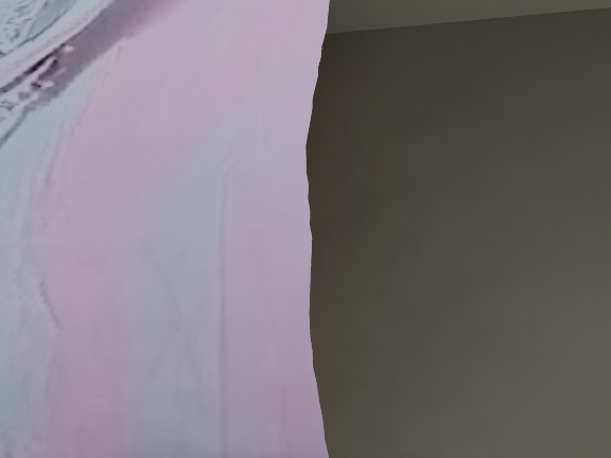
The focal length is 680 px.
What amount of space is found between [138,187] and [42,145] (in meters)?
0.02

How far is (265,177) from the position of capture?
119mm

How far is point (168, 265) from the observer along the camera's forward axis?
114 millimetres

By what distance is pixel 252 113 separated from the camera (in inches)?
4.96

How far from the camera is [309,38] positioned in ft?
0.44

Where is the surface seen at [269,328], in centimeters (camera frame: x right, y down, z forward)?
(-0.6, 1.6, 10.7)

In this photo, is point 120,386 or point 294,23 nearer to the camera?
point 120,386

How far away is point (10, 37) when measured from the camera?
0.454 ft

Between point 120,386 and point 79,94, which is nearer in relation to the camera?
point 120,386

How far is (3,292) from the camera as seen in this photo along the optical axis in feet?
0.37

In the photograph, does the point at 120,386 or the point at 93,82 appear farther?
the point at 93,82

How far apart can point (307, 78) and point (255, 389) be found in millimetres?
60

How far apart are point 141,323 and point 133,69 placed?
5.3cm

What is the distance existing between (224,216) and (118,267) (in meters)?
0.02

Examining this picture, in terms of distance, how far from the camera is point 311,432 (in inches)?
3.92

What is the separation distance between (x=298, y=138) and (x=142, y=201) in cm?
3.0

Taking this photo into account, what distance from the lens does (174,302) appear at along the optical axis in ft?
0.36

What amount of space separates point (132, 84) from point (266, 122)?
2.9 centimetres

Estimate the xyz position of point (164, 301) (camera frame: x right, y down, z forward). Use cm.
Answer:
(-2.3, 1.2, 11.1)

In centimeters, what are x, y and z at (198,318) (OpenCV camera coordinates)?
(-1.7, 1.5, 10.9)

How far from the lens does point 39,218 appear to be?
11.9cm
